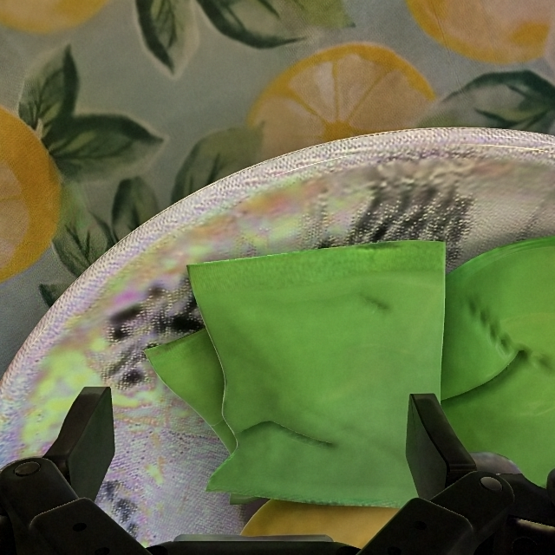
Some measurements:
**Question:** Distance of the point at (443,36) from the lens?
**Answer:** ~24.1 centimetres

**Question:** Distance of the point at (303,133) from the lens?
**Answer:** ~25.0 centimetres

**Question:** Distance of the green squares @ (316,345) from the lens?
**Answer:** ~21.0 centimetres

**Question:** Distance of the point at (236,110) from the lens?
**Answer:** ~24.8 centimetres

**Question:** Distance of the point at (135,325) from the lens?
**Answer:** ~22.2 centimetres

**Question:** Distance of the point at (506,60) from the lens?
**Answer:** ~24.2 centimetres

